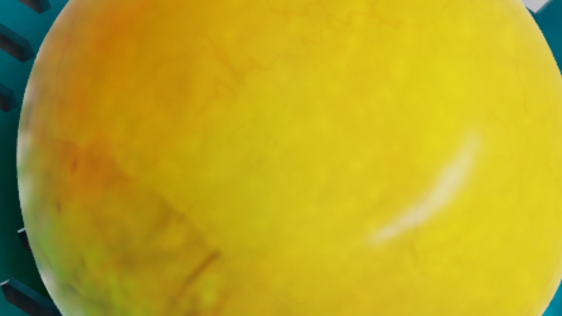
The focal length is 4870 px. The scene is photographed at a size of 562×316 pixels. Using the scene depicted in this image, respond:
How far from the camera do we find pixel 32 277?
60.9cm

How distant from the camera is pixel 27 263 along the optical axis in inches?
23.99

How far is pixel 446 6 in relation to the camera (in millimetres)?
577

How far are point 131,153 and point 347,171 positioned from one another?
0.026 m

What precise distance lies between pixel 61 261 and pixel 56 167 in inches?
0.46

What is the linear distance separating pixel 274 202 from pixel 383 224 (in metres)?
0.013

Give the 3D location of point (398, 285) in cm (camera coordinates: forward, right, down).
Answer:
(57.0, 1.4, 1.5)

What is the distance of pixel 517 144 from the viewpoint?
57.7 centimetres

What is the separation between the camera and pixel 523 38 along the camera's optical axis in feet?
1.918

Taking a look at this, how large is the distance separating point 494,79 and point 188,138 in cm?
3.8

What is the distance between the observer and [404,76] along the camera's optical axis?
0.569 m

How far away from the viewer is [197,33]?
0.571 meters

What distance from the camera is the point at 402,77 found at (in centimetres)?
56.9

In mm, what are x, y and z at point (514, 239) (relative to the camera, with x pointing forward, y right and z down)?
(578, 28, 10)

